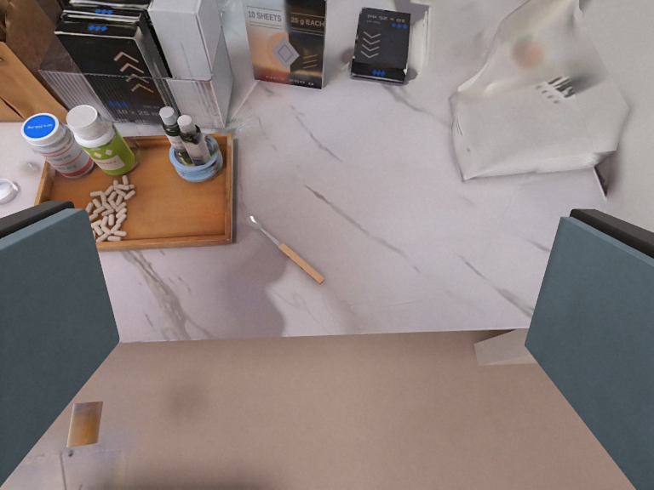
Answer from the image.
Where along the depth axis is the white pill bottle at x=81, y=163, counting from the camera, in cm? It's roughly 55.0 cm from the lens.
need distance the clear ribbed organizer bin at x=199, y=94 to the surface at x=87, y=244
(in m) Straight line: 0.567 m.
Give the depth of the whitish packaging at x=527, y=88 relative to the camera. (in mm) Close to 540 mm.
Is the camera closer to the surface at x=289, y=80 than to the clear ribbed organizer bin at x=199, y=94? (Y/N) N
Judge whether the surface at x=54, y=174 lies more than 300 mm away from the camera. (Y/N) Y
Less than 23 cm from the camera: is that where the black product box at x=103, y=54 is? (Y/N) N
